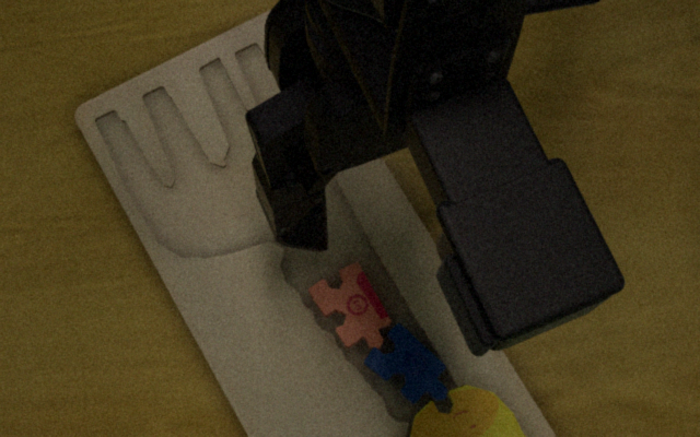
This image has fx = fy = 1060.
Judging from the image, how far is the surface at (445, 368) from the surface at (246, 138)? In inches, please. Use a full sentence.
The distance from the surface at (445, 368) to the surface at (246, 138) is 6.5 inches.
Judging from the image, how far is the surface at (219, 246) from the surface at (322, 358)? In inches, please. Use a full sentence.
The distance from the surface at (219, 246) to the surface at (322, 358) is 3.2 inches.
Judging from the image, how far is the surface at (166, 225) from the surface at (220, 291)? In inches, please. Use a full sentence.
The distance from the surface at (166, 225) to the surface at (220, 291) is 1.9 inches.
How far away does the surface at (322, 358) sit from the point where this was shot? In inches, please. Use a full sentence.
From the viewpoint of this photo, the surface at (322, 358) is 21.2 inches away.
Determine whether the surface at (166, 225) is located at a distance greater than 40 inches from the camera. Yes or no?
No
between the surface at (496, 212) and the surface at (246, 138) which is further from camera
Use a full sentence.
Of the surface at (496, 212) and the surface at (246, 138), the more distant from the viewpoint is the surface at (246, 138).
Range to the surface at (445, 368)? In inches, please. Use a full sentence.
The surface at (445, 368) is at a depth of 21.3 inches.
